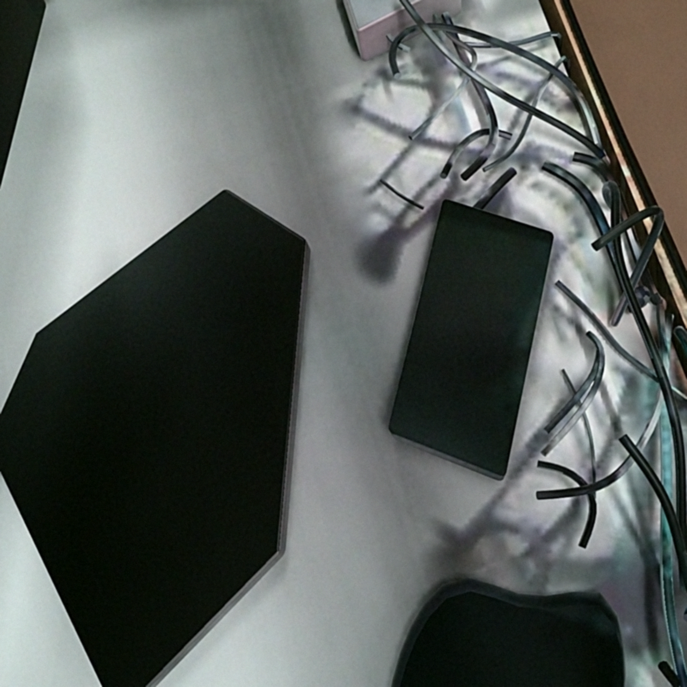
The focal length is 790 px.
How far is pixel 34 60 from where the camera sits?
599 mm

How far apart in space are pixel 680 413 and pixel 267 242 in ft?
0.892

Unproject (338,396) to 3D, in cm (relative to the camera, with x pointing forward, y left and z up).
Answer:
(49.3, 0.3, -3.3)

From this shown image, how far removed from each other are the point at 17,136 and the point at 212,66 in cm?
15.3

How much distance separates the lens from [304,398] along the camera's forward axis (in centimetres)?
49.6

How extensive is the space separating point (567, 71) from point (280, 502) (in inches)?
13.66

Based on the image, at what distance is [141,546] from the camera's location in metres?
0.472

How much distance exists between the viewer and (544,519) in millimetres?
455

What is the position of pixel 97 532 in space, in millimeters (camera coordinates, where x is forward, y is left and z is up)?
(478, 148, -114)

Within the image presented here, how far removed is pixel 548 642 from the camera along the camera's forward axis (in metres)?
0.412

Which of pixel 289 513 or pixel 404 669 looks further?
pixel 289 513

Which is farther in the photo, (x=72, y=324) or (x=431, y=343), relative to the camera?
(x=72, y=324)

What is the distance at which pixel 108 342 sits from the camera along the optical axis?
0.511 m

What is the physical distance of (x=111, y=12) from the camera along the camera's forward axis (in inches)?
23.64

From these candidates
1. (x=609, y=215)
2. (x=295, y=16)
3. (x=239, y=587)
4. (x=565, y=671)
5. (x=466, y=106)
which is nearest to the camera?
(x=565, y=671)

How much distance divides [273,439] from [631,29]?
1.147ft

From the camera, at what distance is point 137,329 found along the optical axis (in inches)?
20.09

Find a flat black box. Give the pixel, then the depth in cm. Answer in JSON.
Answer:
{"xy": [473, 249], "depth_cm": 47.8}
